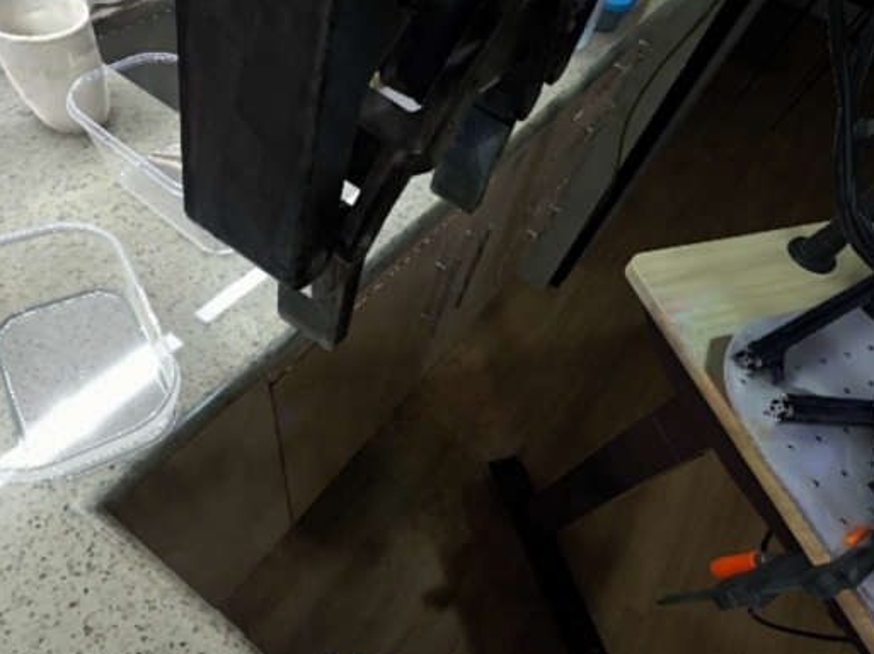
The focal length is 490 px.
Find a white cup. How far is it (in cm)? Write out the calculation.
Position in the image: (65, 50)
Edge pixels: (9, 78), (92, 27)
Span in pixels = sqrt((92 - 9)^2 + (78 - 27)^2) = 97 px
Real span: about 9.0 cm
Distance = focal length * real span / span in pixels = 490 * 9.0 / 97 = 45.5 cm
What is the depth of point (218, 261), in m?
0.45
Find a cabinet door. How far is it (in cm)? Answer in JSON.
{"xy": [362, 370], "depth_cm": 78.2}
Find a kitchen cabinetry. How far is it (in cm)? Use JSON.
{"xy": [590, 121], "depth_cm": 109.3}
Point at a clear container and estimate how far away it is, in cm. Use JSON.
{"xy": [46, 368], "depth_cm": 37.4}
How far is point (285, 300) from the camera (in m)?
0.14
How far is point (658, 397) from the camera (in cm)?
153.2
